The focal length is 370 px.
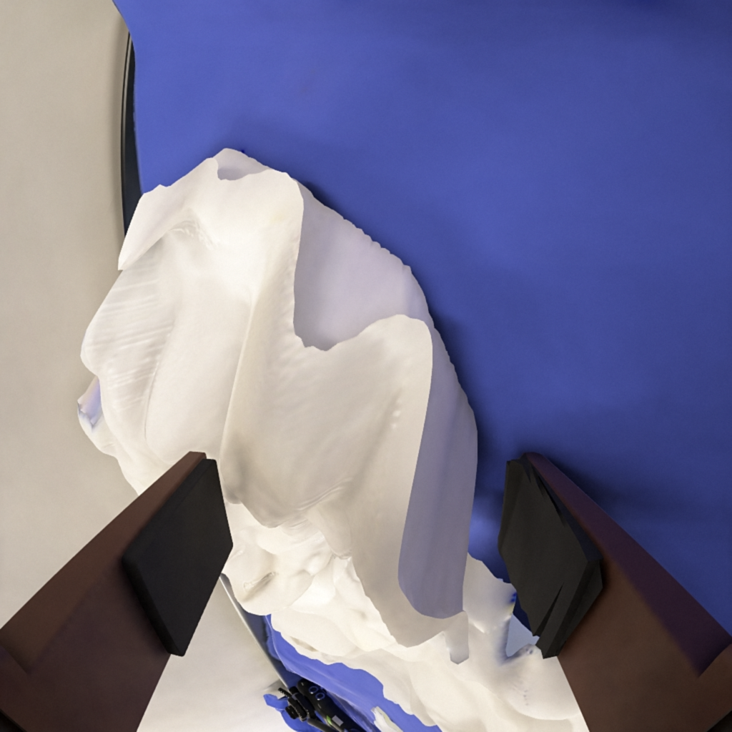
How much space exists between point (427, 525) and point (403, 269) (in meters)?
0.050

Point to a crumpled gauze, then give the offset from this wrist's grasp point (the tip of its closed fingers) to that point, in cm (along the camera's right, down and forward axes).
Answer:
[248,339], offset (-2.1, -3.7, -1.3)

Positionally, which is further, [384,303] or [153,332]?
[153,332]

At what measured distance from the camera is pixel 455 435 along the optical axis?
0.073m

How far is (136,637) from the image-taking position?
0.039 m

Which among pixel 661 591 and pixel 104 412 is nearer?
pixel 661 591

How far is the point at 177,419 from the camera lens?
0.084 metres

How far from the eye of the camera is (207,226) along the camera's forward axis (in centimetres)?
7.0

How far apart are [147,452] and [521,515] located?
0.321ft

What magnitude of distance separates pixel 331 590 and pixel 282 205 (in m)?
0.139

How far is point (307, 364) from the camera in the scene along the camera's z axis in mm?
55

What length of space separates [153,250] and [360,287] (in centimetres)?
6.1

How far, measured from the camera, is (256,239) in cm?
7.1

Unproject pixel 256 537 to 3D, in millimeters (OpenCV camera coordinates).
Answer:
(-38, 60, 116)

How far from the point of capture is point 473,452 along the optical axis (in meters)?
0.076

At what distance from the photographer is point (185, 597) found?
5.2cm

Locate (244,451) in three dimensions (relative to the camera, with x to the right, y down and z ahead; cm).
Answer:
(-2.2, 1.5, 6.2)

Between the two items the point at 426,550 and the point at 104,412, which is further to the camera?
the point at 104,412
